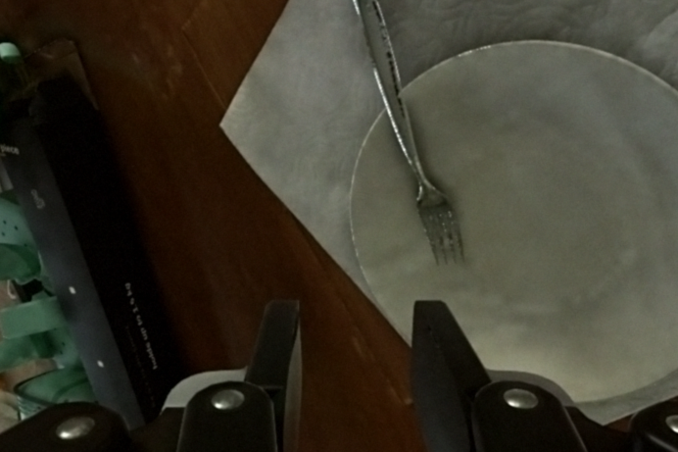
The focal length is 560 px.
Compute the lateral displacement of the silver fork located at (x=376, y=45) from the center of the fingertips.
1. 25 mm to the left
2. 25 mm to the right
2
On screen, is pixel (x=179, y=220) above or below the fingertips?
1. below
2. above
2
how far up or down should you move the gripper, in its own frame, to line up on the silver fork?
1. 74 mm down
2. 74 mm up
2
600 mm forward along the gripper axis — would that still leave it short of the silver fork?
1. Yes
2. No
2
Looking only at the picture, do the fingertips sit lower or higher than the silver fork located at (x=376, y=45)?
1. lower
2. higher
1
